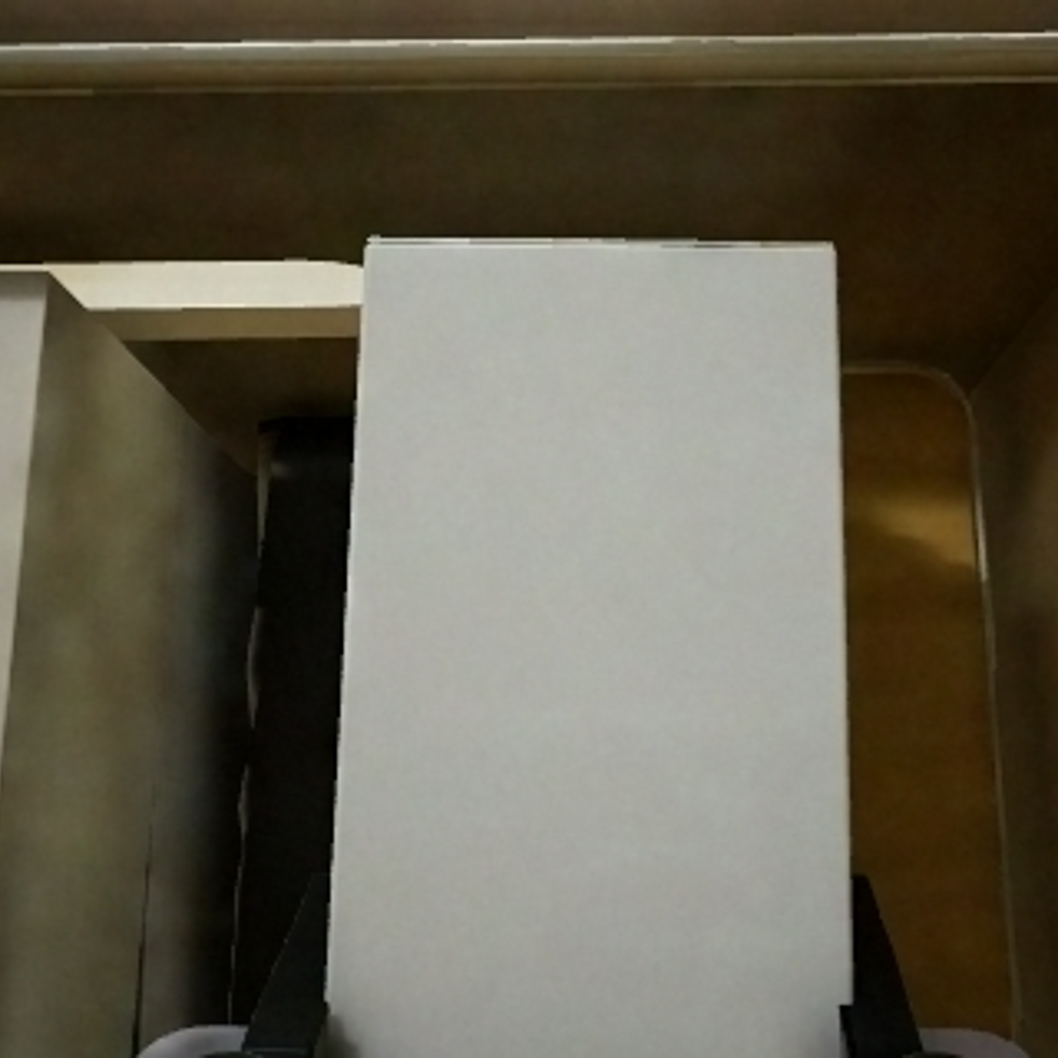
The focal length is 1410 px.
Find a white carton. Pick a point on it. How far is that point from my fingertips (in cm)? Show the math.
Where the fingertips would meet: at (593, 939), depth ≈ 17.6 cm
White carton: at (666, 834), depth ≈ 14.6 cm
Ahead = object depth - fingertip depth = 14.6 - 17.6 = -3.0 cm
Right of the fingertips ≈ 0.8 cm
Down from the fingertips ≈ -1.9 cm
Total distance = sqrt(ahead^2 + right^2 + down^2) = sqrt((-3.0)^2 + 0.8^2 + (-1.9)^2) = 3.6 cm
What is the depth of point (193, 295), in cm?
43.9
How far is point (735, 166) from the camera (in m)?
0.19
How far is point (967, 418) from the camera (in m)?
0.25
